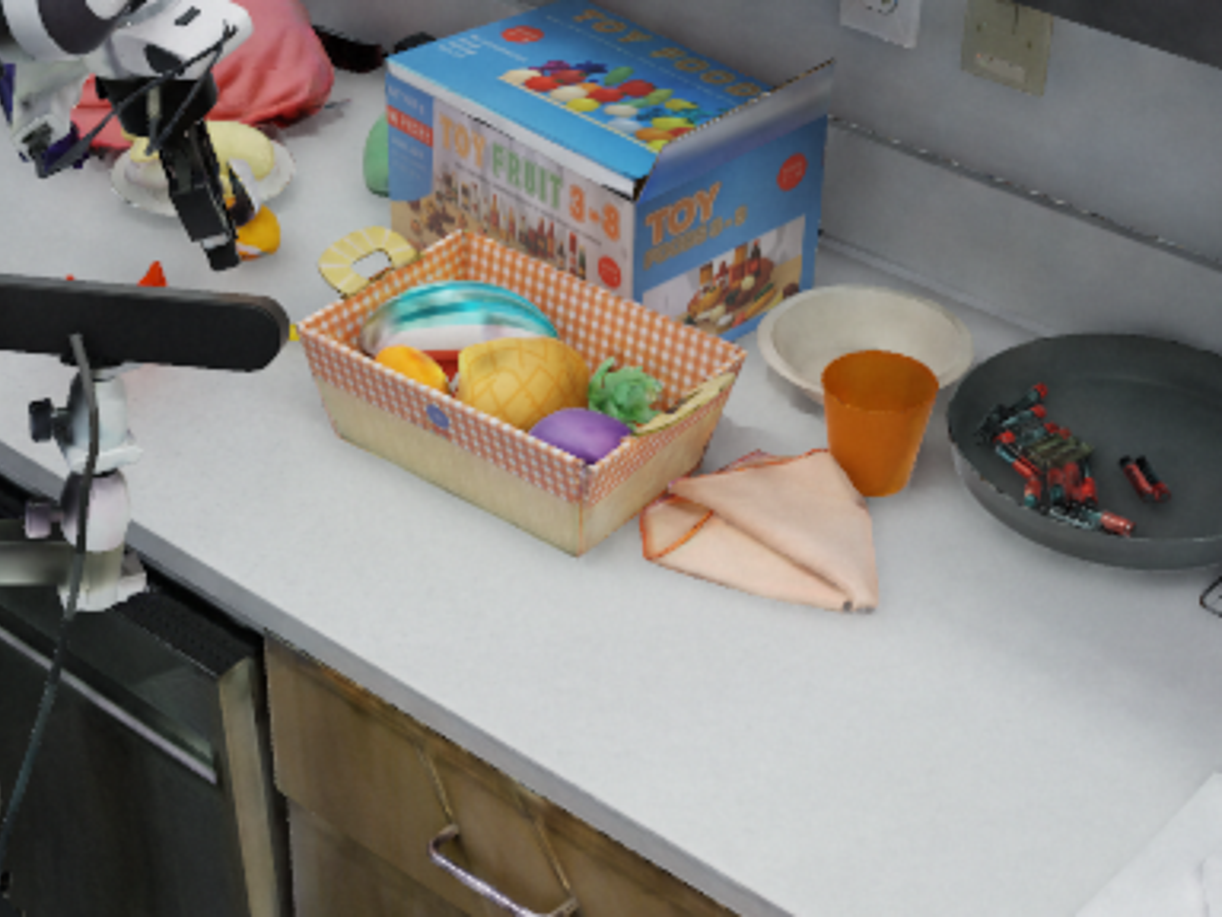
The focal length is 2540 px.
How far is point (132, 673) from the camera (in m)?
1.818
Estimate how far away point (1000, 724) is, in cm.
157.5
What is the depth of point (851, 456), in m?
1.750
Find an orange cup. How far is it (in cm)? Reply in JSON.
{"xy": [879, 437], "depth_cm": 172.8}
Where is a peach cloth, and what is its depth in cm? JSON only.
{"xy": [784, 533], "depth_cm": 170.5}
